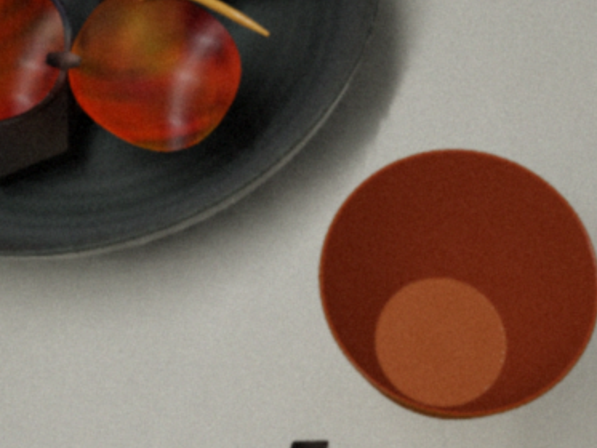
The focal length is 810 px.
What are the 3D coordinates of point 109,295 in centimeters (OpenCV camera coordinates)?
(-7.2, 2.7, 31.4)

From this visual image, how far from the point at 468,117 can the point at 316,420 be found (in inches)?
5.37

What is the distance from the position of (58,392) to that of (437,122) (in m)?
0.180

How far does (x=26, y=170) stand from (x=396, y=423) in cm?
16.9

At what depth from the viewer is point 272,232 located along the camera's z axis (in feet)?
1.042

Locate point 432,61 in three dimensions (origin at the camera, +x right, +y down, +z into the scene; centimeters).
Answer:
(5.7, -6.9, 34.0)

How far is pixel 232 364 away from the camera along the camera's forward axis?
0.982ft

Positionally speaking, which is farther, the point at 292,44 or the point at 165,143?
the point at 292,44

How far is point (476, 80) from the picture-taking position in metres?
0.334

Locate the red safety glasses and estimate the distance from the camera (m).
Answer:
(156, 52), 0.305 m

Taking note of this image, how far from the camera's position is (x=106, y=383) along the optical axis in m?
0.301

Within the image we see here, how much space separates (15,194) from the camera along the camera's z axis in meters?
0.325

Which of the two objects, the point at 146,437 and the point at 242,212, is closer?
the point at 146,437

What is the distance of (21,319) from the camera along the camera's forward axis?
1.031ft

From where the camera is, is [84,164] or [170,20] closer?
[170,20]

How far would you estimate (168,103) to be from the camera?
0.302 metres

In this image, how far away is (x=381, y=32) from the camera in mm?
348
